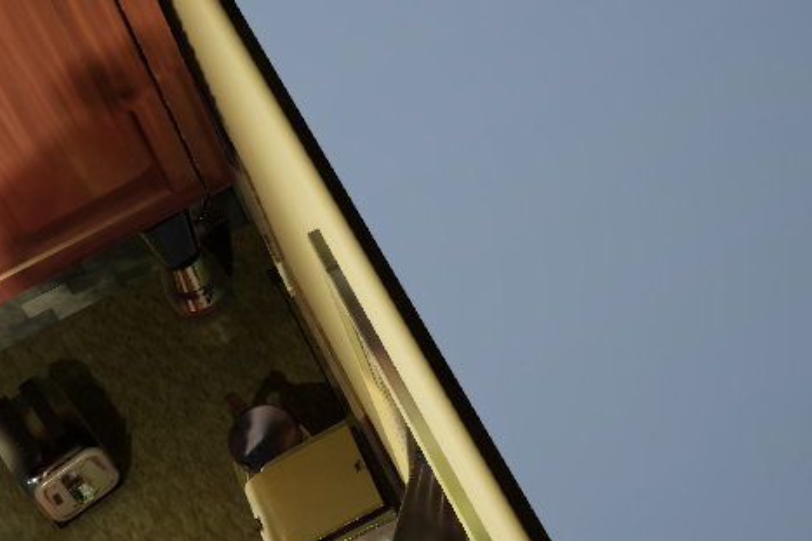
Prompt: Edge to edge, how wide is the steel toaster in m? Return JSON.
Response: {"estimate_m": 0.16}

Prompt: So how long's the steel toaster in m? Return JSON.
Response: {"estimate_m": 0.26}

